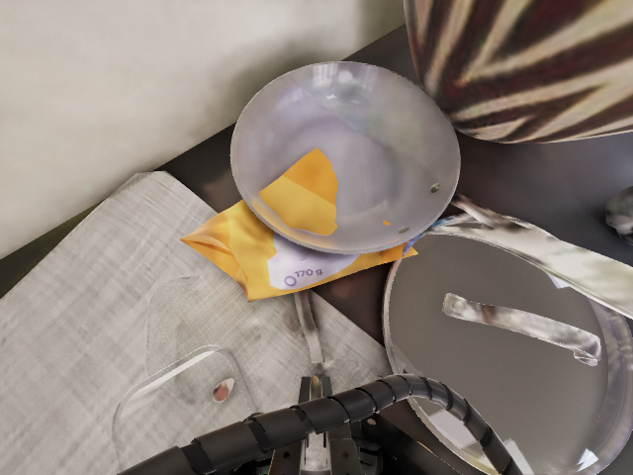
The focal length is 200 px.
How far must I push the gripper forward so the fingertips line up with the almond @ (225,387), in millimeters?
7mm
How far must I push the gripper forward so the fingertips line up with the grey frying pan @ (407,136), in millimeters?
38mm
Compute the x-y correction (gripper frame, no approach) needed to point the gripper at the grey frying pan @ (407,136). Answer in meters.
Right 0.10m, up 0.24m
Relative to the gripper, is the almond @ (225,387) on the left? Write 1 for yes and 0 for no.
1
